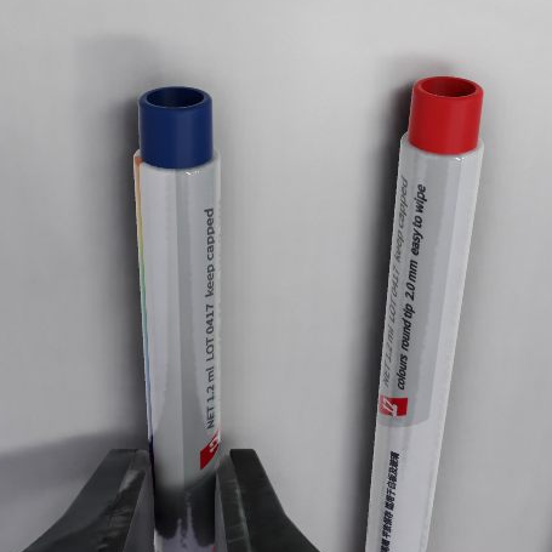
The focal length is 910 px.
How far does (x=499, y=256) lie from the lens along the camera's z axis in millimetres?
140

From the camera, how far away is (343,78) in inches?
4.83

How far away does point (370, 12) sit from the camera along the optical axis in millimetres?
118

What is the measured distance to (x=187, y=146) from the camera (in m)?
0.108

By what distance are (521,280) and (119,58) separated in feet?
0.229

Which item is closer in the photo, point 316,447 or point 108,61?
point 108,61

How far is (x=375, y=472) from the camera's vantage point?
0.152 meters

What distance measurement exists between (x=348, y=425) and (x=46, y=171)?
66 millimetres

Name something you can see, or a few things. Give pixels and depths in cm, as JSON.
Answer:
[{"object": "white pen", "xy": [186, 478], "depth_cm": 13.3}]

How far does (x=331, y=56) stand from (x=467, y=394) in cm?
6.4

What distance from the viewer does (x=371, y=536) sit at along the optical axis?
0.520ft

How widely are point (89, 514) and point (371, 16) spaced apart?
0.242 ft

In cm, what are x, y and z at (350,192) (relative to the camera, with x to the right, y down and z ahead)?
(1.1, -1.2, 13.2)

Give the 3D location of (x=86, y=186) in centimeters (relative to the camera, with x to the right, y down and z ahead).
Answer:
(-2.7, -1.3, 12.7)

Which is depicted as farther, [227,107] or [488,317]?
[488,317]

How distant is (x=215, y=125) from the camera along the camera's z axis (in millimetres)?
124

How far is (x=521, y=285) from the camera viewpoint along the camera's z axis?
0.471 ft
